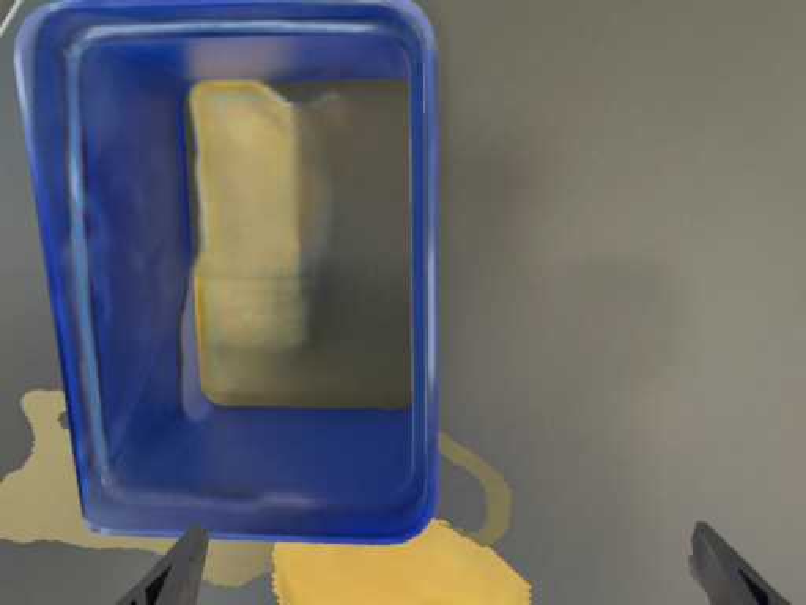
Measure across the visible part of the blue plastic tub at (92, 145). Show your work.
Physical size ~ 10.6 cm
Opposite edges: (46, 272), (437, 272)
Size in pixels = 437 - 46 = 391 px
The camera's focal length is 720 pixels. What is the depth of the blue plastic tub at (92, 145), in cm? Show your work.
Distance from the camera = focal length * physical size / size in pixels = 720 * 10.6 / 391 = 19.5 cm
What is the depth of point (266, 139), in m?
0.26
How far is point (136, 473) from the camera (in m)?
0.23
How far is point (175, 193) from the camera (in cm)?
26.1
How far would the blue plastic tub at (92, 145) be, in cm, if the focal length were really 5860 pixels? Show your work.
Distance from the camera = focal length * physical size / size in pixels = 5860 * 10.6 / 391 = 158.9 cm
